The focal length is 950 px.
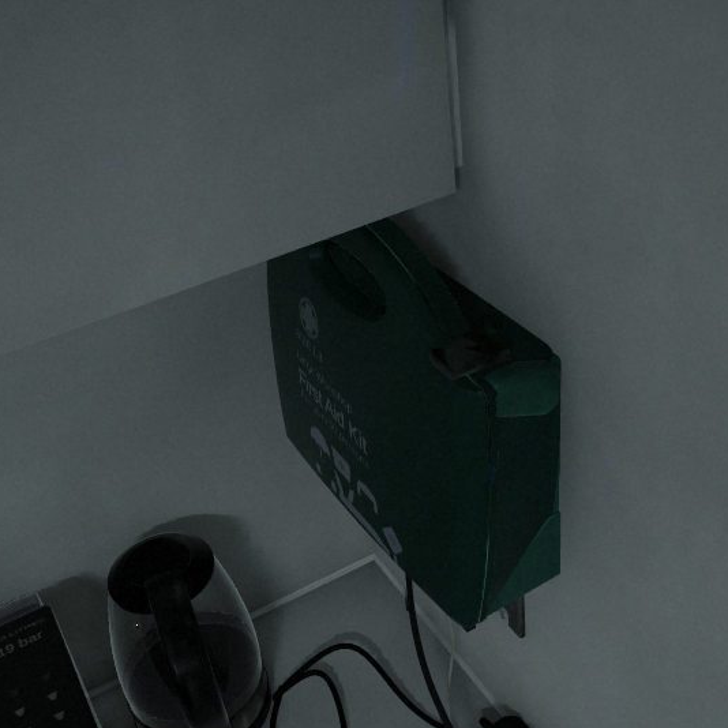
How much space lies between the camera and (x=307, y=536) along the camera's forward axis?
1.223 m

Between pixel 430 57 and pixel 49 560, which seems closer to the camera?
pixel 430 57

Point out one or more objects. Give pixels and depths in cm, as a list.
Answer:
- green container (475, 389): 67.2 cm
- kettle jug (157, 634): 96.9 cm

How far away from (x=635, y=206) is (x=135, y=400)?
0.607 meters

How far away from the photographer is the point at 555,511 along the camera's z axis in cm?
79.6

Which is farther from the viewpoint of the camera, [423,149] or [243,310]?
[243,310]

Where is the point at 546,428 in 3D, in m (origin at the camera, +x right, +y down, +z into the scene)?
(0.139, 0.049, 0.733)

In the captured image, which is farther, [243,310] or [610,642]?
[243,310]

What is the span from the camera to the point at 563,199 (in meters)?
0.636

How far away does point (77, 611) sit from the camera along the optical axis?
1096 mm

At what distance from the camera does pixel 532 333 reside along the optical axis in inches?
28.85

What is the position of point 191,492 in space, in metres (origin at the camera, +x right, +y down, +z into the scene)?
(-0.199, 0.149, 1.100)

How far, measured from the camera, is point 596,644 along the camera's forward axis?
0.824m

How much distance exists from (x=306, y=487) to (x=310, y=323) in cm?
38.3

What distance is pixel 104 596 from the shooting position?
1105 millimetres

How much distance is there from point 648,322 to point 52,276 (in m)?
0.375

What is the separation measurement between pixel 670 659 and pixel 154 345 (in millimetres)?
572

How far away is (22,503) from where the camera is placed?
0.996 metres
